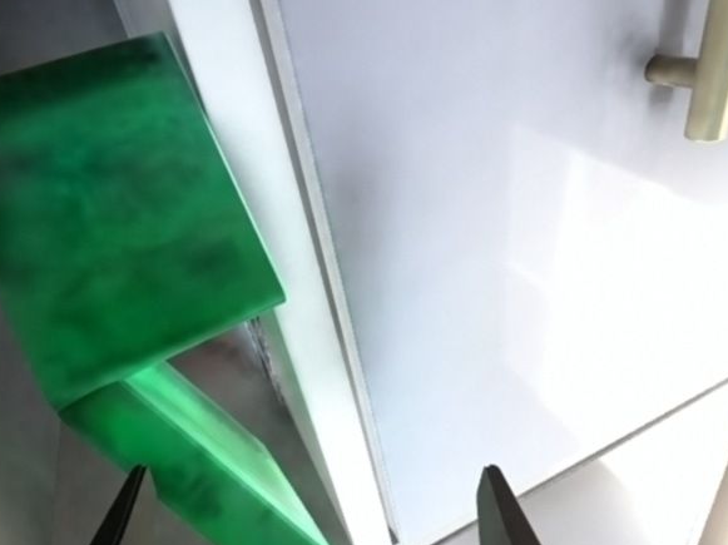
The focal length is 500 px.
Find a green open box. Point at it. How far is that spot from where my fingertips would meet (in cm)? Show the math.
Where the fingertips would meet: at (315, 480), depth: about 11.2 cm
Green open box: at (53, 157), depth: about 12.2 cm
Ahead = object depth - fingertip depth = 12.2 - 11.2 = 1.0 cm
Right of the fingertips: about -6.4 cm
Down from the fingertips: about -7.4 cm
Distance = sqrt(ahead^2 + right^2 + down^2) = sqrt(1.0^2 + (-6.4)^2 + (-7.4)^2) = 9.8 cm
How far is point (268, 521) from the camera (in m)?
0.129
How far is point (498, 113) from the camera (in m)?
0.163
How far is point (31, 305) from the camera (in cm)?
11.8
